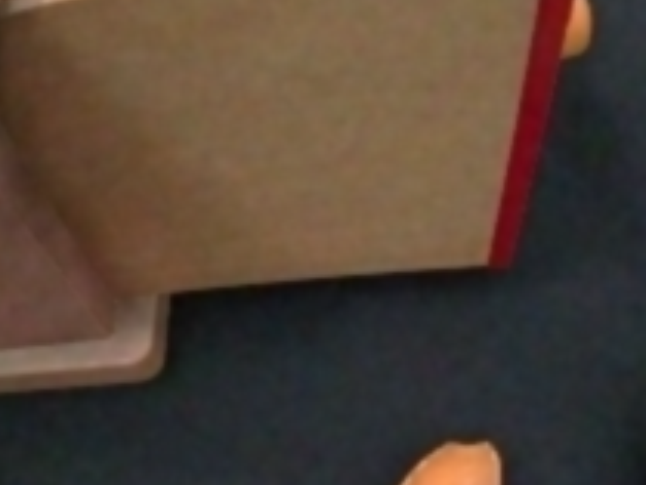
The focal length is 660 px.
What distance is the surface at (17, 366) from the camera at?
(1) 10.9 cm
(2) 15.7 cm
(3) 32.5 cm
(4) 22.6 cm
2
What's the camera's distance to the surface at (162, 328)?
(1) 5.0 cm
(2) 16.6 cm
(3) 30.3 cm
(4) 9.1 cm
2
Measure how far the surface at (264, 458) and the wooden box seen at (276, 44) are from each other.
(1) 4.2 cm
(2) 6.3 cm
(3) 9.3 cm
3
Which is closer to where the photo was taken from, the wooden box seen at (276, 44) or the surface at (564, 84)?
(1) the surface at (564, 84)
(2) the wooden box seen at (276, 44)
2
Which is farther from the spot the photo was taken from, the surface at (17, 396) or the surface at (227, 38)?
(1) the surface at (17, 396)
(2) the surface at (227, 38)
1
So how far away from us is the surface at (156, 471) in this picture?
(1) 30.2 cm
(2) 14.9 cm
2
